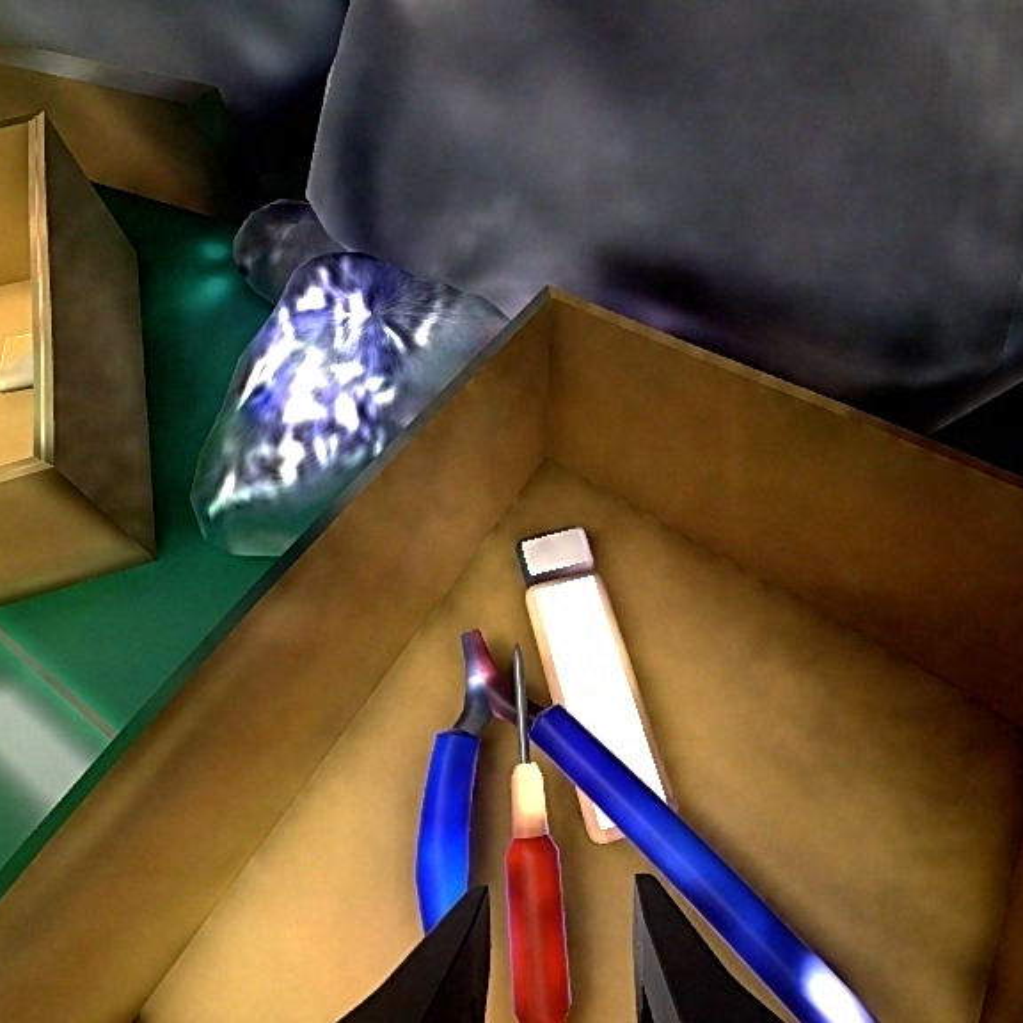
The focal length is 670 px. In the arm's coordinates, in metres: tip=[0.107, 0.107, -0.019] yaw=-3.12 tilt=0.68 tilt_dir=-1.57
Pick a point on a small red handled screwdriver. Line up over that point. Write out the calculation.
Small red handled screwdriver: pixel (526, 849)
Where the gripper would land: (565, 899)
Error right in the image ≈ -0.009 m
Error up in the image ≈ 0.011 m
Image right, in the arm's axes = (cos(yaw), sin(yaw)) = (cos(-3.12), sin(-3.12)) = (-1.000, -0.022)
Image up, in the arm's axes = (-sin(yaw), cos(yaw)) = (0.022, -1.000)
Move = error right · image right + error up · image up = -0.009 · (-1.000, -0.022) + 0.011 · (0.022, -1.000) = (0.009, -0.011) m
New position = tip + move = (0.107, 0.107) + (0.009, -0.011) = (0.116, 0.096) m
Length of the move = √(0.009² + (-0.011)²) = 0.014 m
Lined up already (within 0.02 m)? 0.014 < 0.02, so yes
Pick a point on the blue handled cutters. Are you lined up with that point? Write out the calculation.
Blue handled cutters: pixel (780, 975)
Where the gripper would land: (565, 899)
Error right in the image ≈ 0.049 m
Error up in the image ≈ -0.014 m
Image right, in the arm's axes = (cos(yaw), sin(yaw)) = (cos(-3.12), sin(-3.12)) = (-1.000, -0.022)
Image up, in the arm's axes = (-sin(yaw), cos(yaw)) = (0.022, -1.000)
Move = error right · image right + error up · image up = 0.049 · (-1.000, -0.022) + (-0.014) · (0.022, -1.000) = (-0.049, 0.013) m
New position = tip + move = (0.107, 0.107) + (-0.049, 0.013) = (0.058, 0.120) m
Length of the move = √((-0.049)² + 0.013²) = 0.051 m
Lined up (within 0.02 m)? 0.051 ≥ 0.02, so no
